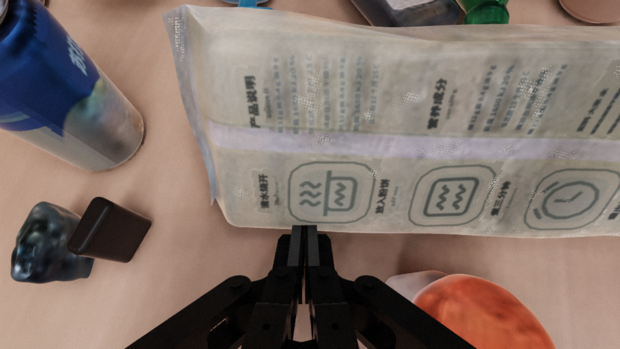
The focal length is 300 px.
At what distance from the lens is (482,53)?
0.117m

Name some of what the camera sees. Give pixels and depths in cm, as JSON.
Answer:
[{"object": "white food package", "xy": [461, 122], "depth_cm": 13.2}]

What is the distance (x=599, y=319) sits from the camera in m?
0.193

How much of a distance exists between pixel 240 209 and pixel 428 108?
106 mm

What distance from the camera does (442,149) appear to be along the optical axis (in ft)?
0.454

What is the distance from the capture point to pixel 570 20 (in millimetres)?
286

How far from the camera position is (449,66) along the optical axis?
0.120 metres

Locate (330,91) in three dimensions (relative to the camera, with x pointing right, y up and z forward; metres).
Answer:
(0.009, 0.035, 0.127)

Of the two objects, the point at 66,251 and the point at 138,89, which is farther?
the point at 138,89

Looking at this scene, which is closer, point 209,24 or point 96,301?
point 209,24

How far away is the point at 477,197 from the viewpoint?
154 mm

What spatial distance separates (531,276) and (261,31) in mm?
224

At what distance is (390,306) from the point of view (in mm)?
112

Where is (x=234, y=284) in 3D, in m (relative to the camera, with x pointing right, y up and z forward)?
(-0.030, -0.044, 0.121)

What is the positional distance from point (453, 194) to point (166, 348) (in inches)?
5.43

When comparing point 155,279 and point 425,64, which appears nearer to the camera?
point 425,64

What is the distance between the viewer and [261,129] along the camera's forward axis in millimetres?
136

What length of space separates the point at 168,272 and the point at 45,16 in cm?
15.7
